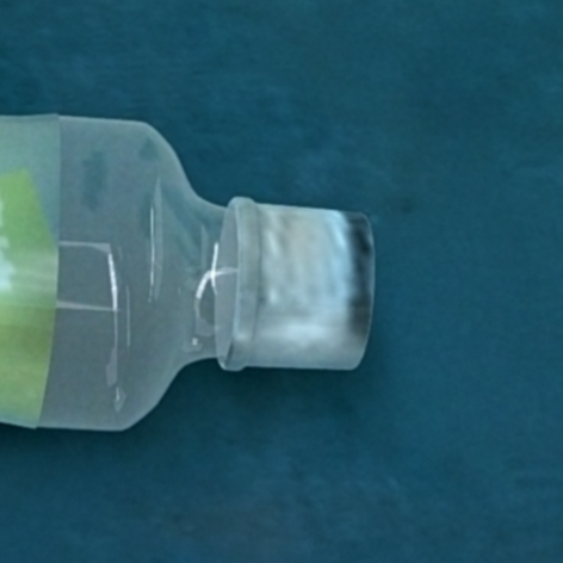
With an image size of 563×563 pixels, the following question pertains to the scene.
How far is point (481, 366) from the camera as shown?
22.24 inches

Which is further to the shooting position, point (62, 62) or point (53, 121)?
point (62, 62)

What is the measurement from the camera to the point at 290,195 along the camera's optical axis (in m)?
0.58

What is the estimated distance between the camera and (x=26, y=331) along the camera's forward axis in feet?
1.63

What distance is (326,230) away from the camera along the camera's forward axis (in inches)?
20.60

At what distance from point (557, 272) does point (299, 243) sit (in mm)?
84

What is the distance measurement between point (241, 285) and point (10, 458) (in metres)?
0.06

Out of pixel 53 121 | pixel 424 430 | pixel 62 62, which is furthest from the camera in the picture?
pixel 62 62

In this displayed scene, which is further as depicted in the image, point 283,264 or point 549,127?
point 549,127

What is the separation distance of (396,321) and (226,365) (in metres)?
0.05

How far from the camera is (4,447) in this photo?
53.5 cm

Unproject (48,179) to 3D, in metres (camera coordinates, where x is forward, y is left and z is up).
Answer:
(0.504, 0.044, 0.019)

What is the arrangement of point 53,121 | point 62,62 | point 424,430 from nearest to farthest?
point 53,121 < point 424,430 < point 62,62

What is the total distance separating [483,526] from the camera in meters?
0.54

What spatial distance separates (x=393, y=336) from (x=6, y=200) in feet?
0.34

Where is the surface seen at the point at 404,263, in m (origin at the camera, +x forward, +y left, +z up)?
(0.576, -0.027, 0.004)

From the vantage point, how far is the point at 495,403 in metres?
0.56

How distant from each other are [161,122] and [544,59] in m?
0.09

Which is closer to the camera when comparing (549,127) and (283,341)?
(283,341)

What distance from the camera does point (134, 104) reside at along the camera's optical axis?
0.59 metres

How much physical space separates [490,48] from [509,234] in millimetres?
51

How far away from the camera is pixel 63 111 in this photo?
58.2cm

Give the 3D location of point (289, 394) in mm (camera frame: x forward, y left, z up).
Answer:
(553, -2, -23)
